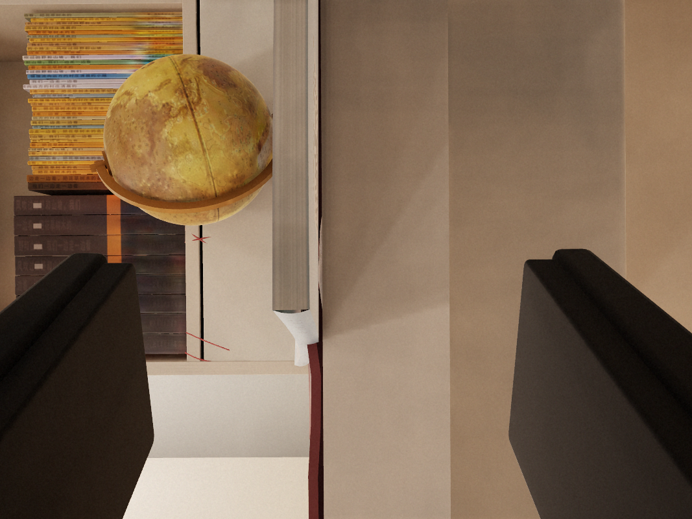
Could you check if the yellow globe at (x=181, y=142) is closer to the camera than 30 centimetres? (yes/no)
No.

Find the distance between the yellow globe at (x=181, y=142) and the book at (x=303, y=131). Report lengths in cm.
69 centimetres.

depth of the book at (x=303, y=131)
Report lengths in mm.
98 millimetres.

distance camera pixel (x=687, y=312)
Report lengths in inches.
39 inches.

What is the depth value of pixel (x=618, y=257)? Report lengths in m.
0.21 metres.

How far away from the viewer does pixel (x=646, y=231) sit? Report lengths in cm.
98 centimetres.

